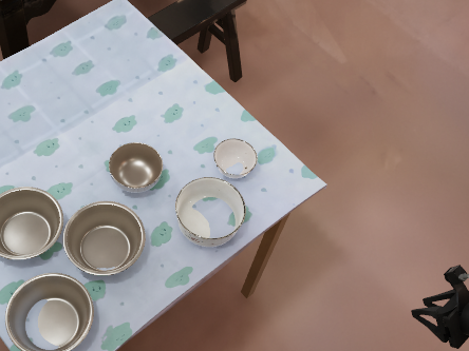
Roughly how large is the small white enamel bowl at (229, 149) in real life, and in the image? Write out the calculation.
Physical size ≈ 10.0 cm
Edge pixels: (217, 166), (253, 148)
Size in pixels = √((253 − 217)² + (166 − 148)²) = 40 px
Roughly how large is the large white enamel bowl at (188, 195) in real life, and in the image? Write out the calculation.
Physical size ≈ 16.2 cm
Edge pixels: (175, 211), (246, 211)
Size in pixels = 246 − 175 = 71 px
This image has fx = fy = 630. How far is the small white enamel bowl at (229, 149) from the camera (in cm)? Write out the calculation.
Distance from the camera = focal length × physical size ÷ size in pixels = 630 × 10.0 ÷ 40 = 157.5 cm
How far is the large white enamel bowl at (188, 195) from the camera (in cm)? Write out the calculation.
Distance from the camera = focal length × physical size ÷ size in pixels = 630 × 16.2 ÷ 71 = 143.7 cm
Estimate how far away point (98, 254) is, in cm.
144.0
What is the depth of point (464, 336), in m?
1.12
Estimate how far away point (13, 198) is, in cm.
145.3
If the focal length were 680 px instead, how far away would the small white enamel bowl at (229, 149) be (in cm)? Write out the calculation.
Distance from the camera = focal length × physical size ÷ size in pixels = 680 × 10.0 ÷ 40 = 170.0 cm
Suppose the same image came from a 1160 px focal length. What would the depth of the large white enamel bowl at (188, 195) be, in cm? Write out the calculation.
Distance from the camera = focal length × physical size ÷ size in pixels = 1160 × 16.2 ÷ 71 = 264.7 cm
